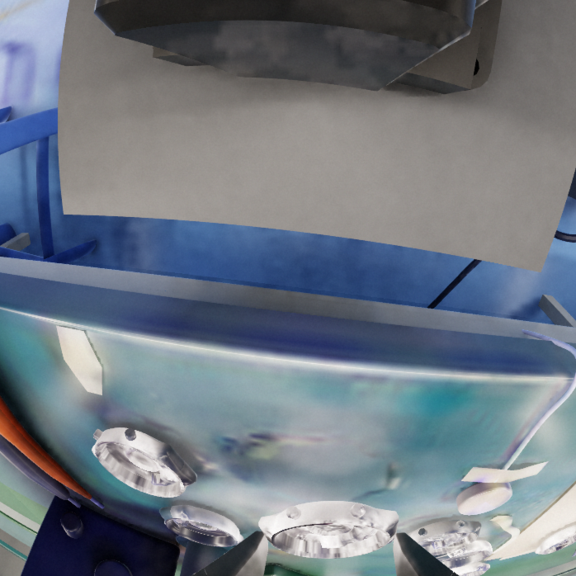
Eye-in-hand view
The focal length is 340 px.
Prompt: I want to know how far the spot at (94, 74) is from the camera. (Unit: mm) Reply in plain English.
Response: The spot at (94, 74) has a depth from the camera of 66 mm.

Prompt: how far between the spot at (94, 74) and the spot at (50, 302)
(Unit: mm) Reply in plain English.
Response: In the real scene, the spot at (94, 74) and the spot at (50, 302) are separated by 86 mm, point to point.

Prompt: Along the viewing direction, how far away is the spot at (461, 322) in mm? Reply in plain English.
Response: The photo places the spot at (461, 322) at a depth of 140 mm.

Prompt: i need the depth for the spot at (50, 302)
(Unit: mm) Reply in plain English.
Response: By my estimate, the spot at (50, 302) is 112 mm from the camera.

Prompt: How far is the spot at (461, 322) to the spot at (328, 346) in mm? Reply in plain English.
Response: The distance of the spot at (461, 322) from the spot at (328, 346) is about 76 mm.

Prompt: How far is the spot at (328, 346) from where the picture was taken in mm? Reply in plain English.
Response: The estimated depth of the spot at (328, 346) from the camera is 103 mm.

